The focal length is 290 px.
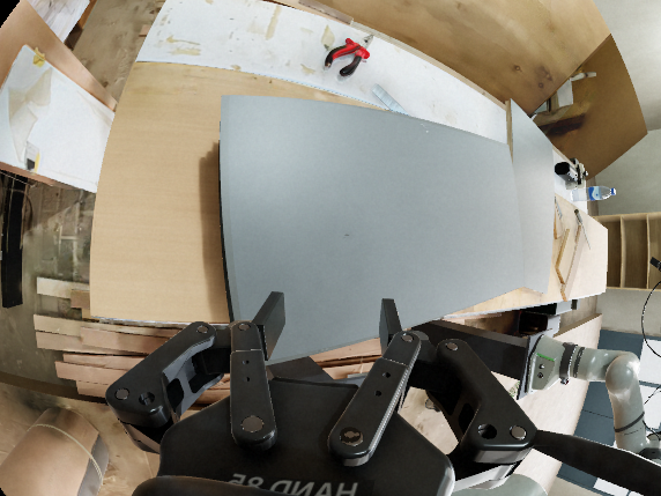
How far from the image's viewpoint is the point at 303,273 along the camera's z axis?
334mm

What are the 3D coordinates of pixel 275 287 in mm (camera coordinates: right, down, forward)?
(-63, 44, 319)

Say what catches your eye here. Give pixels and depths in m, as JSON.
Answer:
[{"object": "wooden strip", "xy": [42, 284], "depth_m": 0.764}, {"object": "plastic water bottle", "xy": [601, 193], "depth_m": 0.783}, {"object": "long wooden block", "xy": [581, 237], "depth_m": 0.955}, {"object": "small white leaning board", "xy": [56, 147], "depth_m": 0.595}, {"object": "grey board", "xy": [346, 209], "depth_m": 0.362}, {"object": "long white board", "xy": [287, 35], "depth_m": 0.442}]

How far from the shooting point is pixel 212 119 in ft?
1.30

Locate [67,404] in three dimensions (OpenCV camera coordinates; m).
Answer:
(-1.120, 0.633, 0.703)

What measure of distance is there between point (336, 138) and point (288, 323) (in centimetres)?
24.4

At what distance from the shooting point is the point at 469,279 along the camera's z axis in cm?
45.8

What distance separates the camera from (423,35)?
4.078 ft

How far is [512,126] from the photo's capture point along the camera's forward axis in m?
0.69

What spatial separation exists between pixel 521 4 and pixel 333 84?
64.49 inches

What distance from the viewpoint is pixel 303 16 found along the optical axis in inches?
17.89

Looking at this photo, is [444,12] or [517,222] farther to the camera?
[444,12]

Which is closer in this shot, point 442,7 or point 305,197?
point 305,197

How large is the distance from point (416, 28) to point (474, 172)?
1.31m

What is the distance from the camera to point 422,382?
105 millimetres

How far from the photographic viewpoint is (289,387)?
3.33 inches

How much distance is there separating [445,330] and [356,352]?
0.43 m

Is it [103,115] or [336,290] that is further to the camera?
[103,115]
